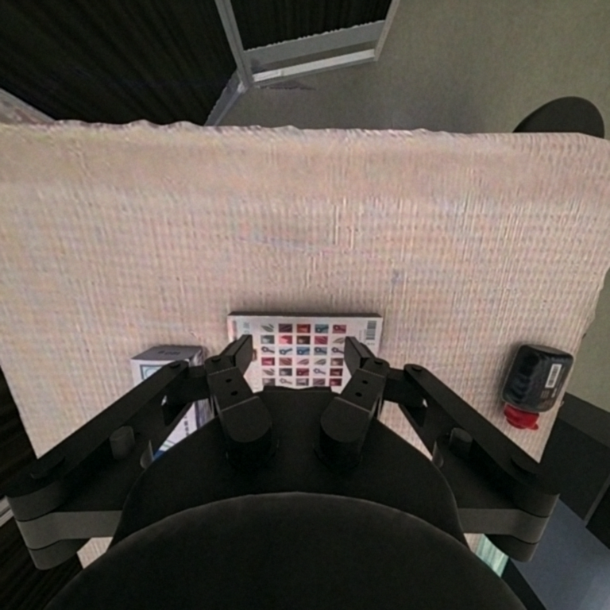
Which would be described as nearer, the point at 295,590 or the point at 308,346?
the point at 295,590

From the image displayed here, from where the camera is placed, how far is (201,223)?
18.5 cm

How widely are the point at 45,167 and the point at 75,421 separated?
294 millimetres

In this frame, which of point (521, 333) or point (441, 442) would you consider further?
point (521, 333)

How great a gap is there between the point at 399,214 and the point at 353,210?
0.05 metres

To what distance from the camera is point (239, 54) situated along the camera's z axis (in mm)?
615

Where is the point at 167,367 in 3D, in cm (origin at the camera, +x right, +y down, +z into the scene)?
(-6.9, 3.2, 9.0)

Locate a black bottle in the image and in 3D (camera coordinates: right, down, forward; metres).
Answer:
(533, 371), at (0.259, 0.075, 0.203)

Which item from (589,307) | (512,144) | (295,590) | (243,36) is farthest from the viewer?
(243,36)

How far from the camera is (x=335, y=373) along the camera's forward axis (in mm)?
207

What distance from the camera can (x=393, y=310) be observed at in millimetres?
210

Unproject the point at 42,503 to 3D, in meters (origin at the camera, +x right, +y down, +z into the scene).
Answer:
(-0.061, 0.046, 0.042)

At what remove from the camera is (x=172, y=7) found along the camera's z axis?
0.44m

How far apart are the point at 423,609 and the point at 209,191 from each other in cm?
24.0

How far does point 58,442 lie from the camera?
0.782ft

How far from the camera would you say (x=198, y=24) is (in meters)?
0.50

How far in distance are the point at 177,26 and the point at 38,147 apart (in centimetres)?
66.7

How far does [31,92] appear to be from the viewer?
1.235 feet
